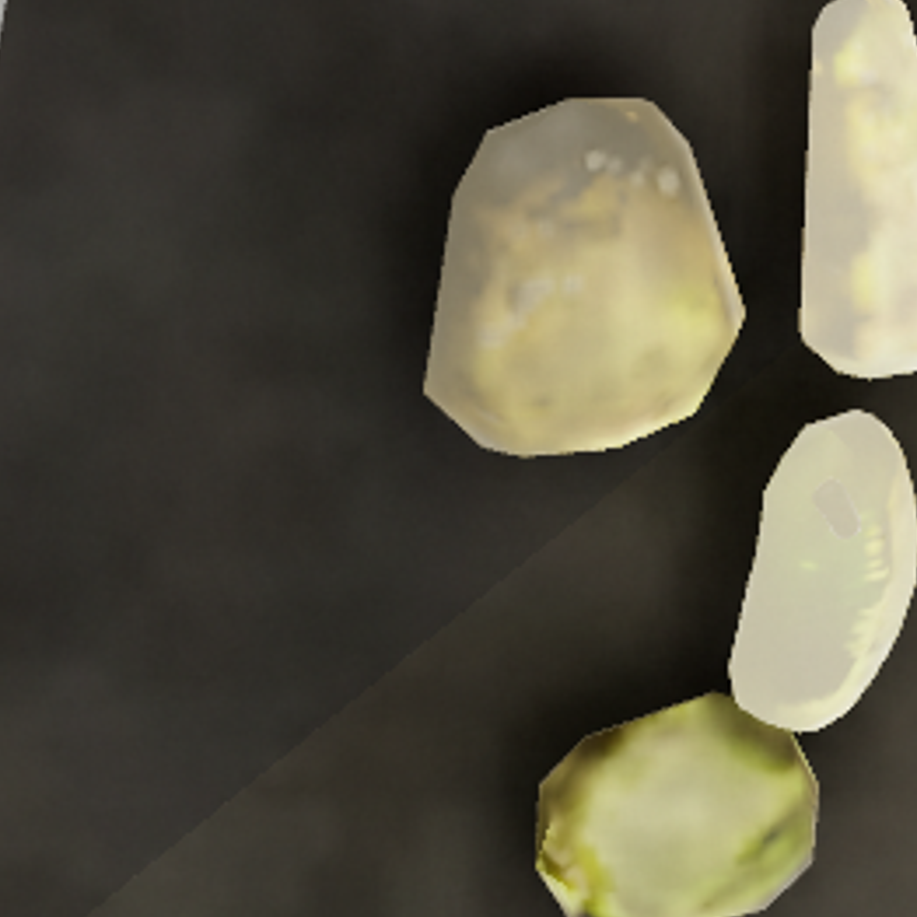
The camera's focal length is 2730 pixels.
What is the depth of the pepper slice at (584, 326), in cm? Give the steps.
Actual span ≈ 2.5 cm
Opposite edges: (584, 98), (584, 451)
Apparent span = 451 − 98 = 353 px
Depth = focal length × actual span ÷ apparent span = 2730 × 2.5 ÷ 353 = 19.3 cm
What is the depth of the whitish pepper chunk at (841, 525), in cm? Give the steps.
Actual span ≈ 2.6 cm
Opposite edges: (801, 731), (864, 413)
Apparent span = √((864 − 801)² + (731 − 413)²) = 324 px
Depth = focal length × actual span ÷ apparent span = 2730 × 2.6 ÷ 324 = 21.9 cm
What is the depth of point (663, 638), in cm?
22.5
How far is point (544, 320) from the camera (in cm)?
18.6
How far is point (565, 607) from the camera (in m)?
0.219
